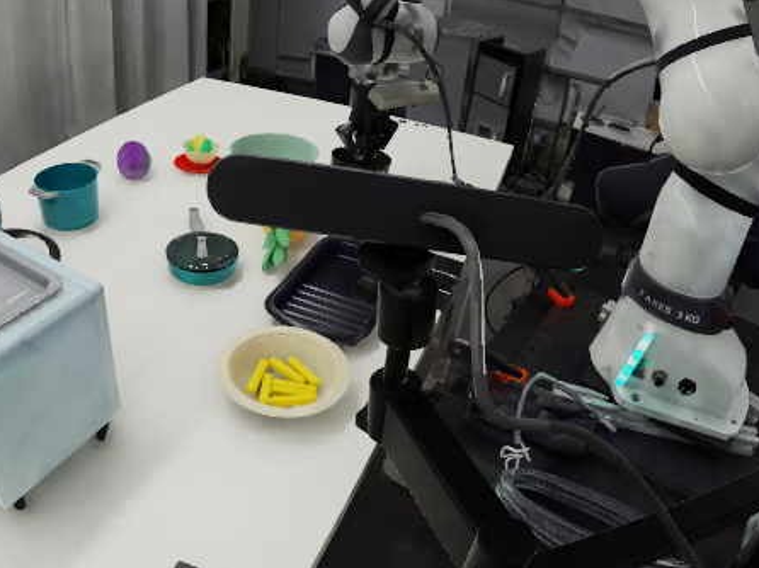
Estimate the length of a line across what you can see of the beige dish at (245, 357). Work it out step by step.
True size ~ 15.8 cm
Opposite edges: (216, 372), (350, 372)
Size in pixels = 350 - 216 = 134 px
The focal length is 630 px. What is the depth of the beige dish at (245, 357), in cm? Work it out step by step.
Depth = focal length * true size / size in pixels = 630 * 15.8 / 134 = 74.3 cm
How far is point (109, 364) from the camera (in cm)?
61.6
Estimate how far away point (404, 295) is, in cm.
26.7
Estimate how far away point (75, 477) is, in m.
0.607
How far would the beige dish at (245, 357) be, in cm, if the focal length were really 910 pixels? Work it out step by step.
Depth = focal length * true size / size in pixels = 910 * 15.8 / 134 = 107.3 cm
